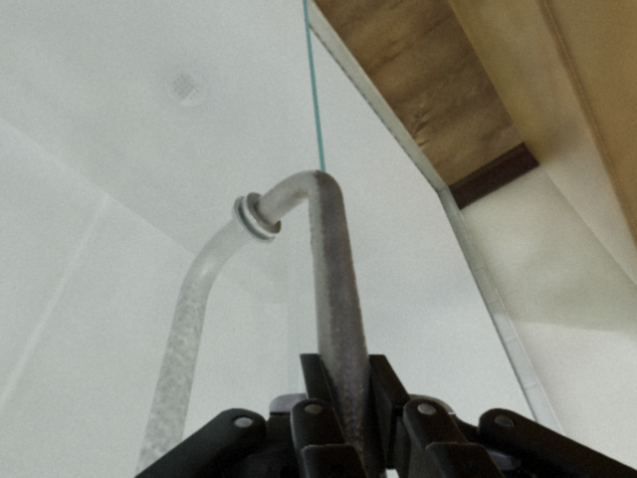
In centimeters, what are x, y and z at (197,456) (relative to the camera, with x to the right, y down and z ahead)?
(-2.6, 4.7, 9.4)

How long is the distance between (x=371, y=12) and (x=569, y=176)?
24.16 inches

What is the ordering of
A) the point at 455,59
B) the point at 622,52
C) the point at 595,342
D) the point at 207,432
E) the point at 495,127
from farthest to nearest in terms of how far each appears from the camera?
the point at 495,127
the point at 455,59
the point at 595,342
the point at 622,52
the point at 207,432

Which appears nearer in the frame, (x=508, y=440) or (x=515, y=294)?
(x=508, y=440)

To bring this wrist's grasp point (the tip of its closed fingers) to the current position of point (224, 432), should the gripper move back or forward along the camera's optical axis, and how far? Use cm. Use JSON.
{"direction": "back", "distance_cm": 6.1}

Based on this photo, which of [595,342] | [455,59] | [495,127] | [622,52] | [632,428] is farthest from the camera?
[495,127]

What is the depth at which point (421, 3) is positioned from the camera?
1086 millimetres

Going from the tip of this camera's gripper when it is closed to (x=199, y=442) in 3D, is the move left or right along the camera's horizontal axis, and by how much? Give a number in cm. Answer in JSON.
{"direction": "left", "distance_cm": 3.5}

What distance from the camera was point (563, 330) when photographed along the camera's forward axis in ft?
3.197

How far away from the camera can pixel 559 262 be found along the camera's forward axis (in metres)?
1.071

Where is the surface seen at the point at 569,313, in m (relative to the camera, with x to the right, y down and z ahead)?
(0.549, 0.163, 0.988)

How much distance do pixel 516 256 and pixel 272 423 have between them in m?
1.159

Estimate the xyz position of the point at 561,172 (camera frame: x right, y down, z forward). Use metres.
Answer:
(0.482, -0.132, 0.896)

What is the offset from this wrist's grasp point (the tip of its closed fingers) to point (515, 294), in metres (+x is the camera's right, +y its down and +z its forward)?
(0.471, 0.083, 0.930)

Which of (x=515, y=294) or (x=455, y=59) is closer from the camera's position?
(x=515, y=294)

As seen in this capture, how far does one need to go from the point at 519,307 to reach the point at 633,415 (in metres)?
0.311

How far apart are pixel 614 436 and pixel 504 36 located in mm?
718

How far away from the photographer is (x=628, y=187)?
58.6 centimetres

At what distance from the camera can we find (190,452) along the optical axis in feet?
0.312

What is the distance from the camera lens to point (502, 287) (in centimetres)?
112.8

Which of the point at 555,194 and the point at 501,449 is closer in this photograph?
the point at 501,449

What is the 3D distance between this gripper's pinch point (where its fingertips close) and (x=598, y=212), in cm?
77.8

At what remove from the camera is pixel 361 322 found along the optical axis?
0.552 feet

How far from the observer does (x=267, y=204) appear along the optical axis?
264 millimetres

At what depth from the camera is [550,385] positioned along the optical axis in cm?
92.6

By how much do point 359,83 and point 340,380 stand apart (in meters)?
1.141

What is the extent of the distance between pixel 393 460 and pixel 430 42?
3.939ft
